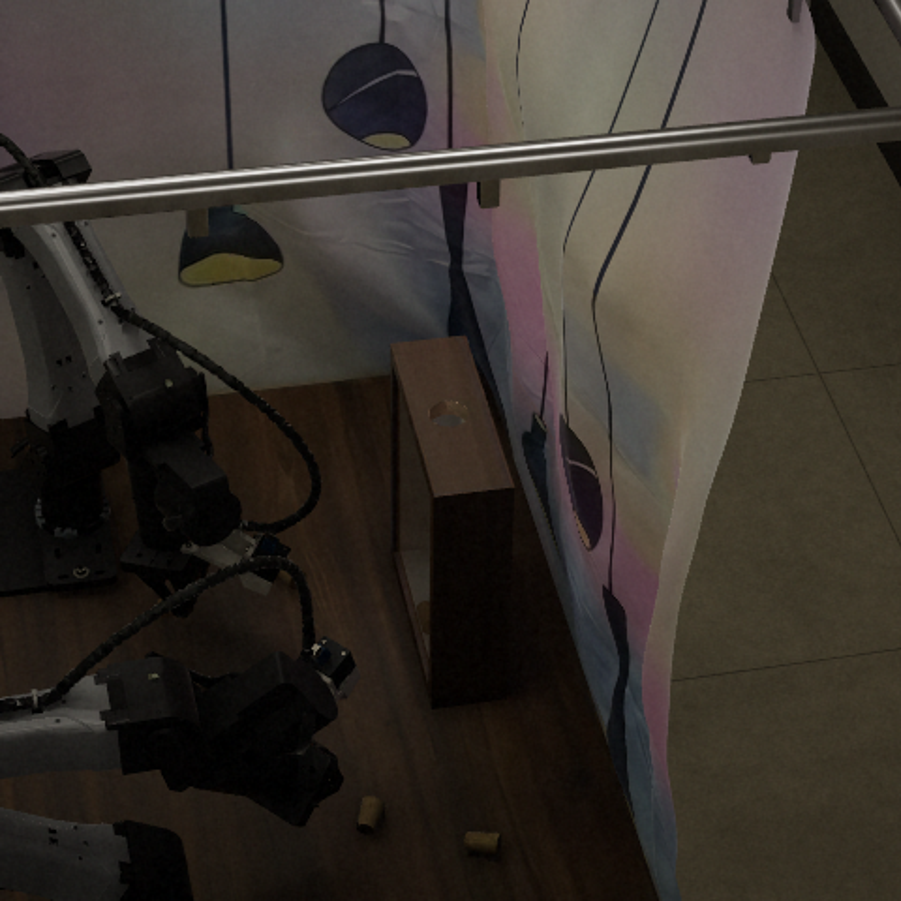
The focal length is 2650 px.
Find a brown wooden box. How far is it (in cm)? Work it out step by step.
Position in the image: (470, 657)
Opposite edges: (452, 336), (452, 707)
Apparent size = 707 - 336 = 371 px
Real size ≈ 35.2 cm
Depth = focal length × real size / apparent size = 2650 × 35.2 / 371 = 251.4 cm
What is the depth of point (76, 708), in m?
2.023
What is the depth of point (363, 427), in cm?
282.3
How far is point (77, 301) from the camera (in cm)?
237.0
